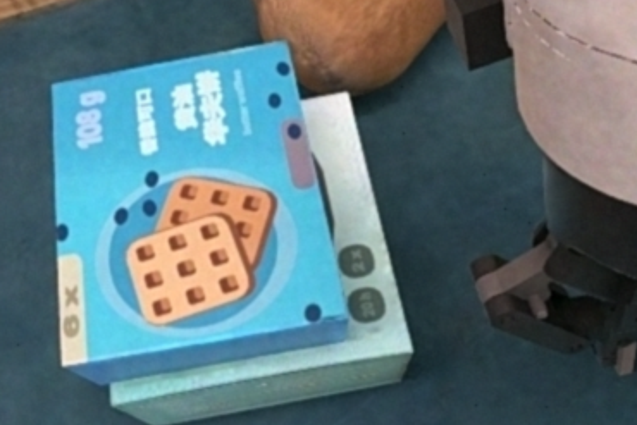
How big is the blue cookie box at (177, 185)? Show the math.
Physical size ≈ 16.5 cm
Endpoints: (155, 63), (210, 364)
Size in pixels = √((210 − 155)² + (364 − 63)²) = 306 px
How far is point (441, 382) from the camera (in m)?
0.433
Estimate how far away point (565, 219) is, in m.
0.201
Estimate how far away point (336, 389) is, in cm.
42.3
